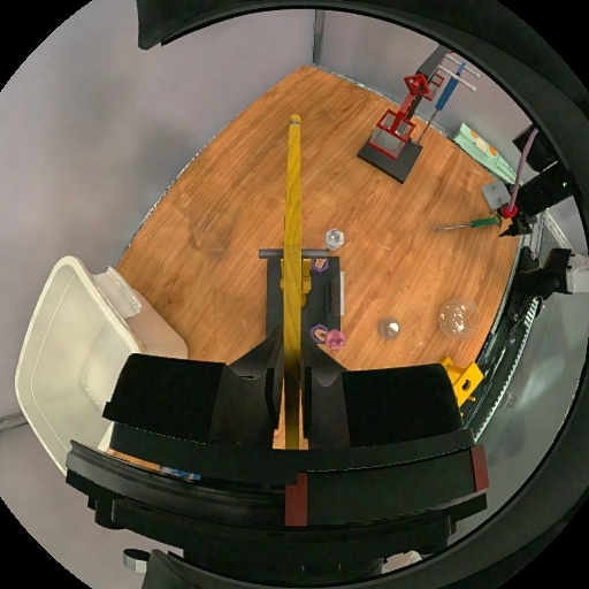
does the camera sit more than 50 cm from the clear glass flask at (x=464, y=316)
(Y/N)

N.

Quick check: how far is the light green cloth at (x=472, y=150) from the clear glass flask at (x=464, y=316)? Reply in plain English.

Straight line: 45.1 cm.

depth of the light green cloth at (x=472, y=150)
Reply in plain English.

Maybe 43.5 cm.

What's the distance to the yellow beam at (x=293, y=299) from the camera position? Reply in plain English.

Estimated at 11.3 cm.

